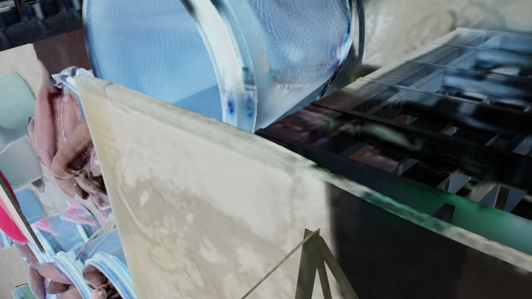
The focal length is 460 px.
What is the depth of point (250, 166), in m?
0.17
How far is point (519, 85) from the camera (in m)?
0.28
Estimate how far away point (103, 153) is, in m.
0.27
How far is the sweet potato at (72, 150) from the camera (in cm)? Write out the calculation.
Real size ≈ 4.0 cm
Edges: (64, 143), (88, 163)
Size in the image = √((88 − 64)² + (163 − 143)²) = 31 px
Depth = focal length × real size ÷ size in the image = 460 × 4.0 ÷ 31 = 59.4 cm
